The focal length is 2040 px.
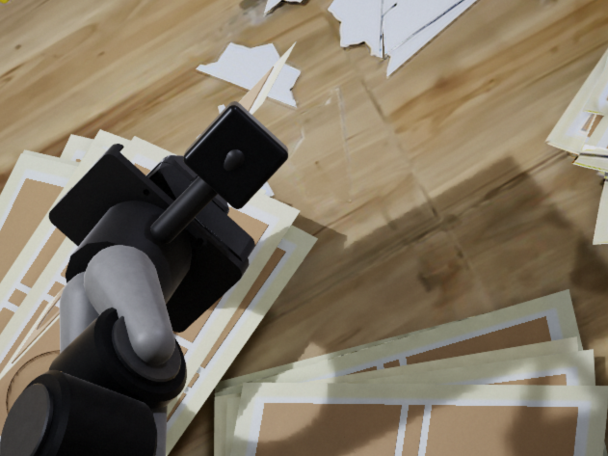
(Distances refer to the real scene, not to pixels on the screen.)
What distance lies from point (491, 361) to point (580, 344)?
0.06m

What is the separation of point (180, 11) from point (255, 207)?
0.781ft

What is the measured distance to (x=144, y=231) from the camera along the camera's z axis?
110.5cm

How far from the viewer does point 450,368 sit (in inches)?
54.73

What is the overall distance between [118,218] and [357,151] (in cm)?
42.4

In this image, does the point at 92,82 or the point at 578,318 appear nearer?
the point at 578,318

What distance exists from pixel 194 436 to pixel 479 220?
0.25 m

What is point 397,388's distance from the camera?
1395 mm

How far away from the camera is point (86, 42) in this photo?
5.422ft

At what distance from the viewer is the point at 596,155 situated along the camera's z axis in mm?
1401

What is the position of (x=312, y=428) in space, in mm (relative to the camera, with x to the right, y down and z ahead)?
(6, 138, 1402)

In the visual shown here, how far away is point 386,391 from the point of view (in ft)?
4.58

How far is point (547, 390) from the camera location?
1.35 m

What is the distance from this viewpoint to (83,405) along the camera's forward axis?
99.1 cm

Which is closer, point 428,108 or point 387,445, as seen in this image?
point 387,445

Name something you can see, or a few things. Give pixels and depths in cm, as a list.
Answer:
- card scrap (356,25): 156.1 cm

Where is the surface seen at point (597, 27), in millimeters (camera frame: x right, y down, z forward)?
(214, -146, 1487)

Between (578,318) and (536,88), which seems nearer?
(578,318)
